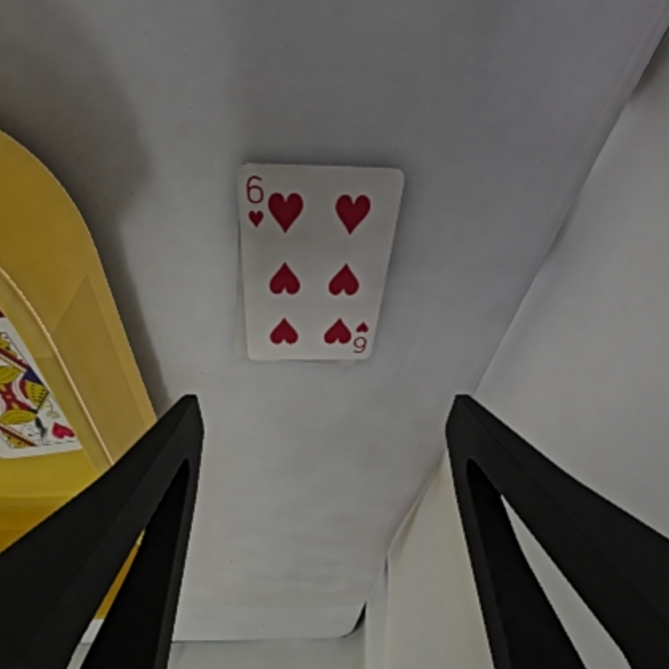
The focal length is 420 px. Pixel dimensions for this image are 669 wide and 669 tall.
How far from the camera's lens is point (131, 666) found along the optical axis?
74 mm

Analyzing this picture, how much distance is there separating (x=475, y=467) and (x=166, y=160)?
0.13 m

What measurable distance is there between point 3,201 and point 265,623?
0.44 metres

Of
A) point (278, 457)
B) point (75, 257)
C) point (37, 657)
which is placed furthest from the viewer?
point (278, 457)

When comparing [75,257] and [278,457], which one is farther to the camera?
[278,457]

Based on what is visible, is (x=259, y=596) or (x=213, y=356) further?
(x=259, y=596)

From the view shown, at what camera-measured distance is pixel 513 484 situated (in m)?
0.08

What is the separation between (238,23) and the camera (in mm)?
112

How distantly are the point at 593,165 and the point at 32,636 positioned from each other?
0.600ft

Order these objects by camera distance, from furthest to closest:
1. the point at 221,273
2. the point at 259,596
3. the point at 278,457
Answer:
the point at 259,596 > the point at 278,457 > the point at 221,273

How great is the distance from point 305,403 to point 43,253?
0.13 m

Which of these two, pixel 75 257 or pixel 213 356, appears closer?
pixel 75 257

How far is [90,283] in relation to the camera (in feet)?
0.42

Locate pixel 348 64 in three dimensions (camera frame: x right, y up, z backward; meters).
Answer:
(0.003, 0.077, -0.121)

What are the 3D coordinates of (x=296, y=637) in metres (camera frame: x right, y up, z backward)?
(-0.043, -0.326, -0.436)

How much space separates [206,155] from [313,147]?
1.35 inches

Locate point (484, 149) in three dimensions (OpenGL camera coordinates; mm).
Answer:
(48, 60, -141)

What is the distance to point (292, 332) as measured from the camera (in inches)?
6.88

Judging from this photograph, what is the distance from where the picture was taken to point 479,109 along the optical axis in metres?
0.13

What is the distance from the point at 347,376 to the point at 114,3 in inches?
6.10

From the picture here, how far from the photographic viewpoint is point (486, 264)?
168 mm

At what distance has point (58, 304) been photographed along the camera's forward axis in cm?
10.7

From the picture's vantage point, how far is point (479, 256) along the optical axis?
166mm
